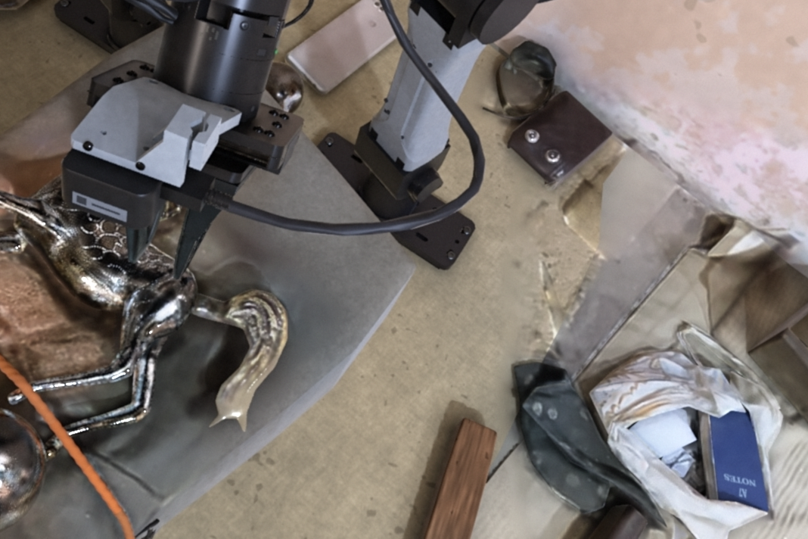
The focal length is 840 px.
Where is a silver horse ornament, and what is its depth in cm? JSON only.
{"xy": [168, 303], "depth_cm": 53.6}
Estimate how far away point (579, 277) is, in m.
0.956
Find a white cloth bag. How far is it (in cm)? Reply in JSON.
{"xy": [643, 373], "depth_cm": 88.2}
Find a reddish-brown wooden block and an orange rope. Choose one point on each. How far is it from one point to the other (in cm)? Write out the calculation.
Reddish-brown wooden block: pixel (455, 493), depth ≈ 77.1 cm
Orange rope: pixel (11, 372), depth ≈ 48.7 cm
Offset in the image plane ≈ 34.2 cm
Depth offset = 77.1 − 48.7 = 28.4 cm
Straight-line distance = √(offset in the image plane² + depth offset²) = √(34.2² + 28.4²) = 44.5 cm
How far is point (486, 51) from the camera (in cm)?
110.9
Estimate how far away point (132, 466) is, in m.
0.522
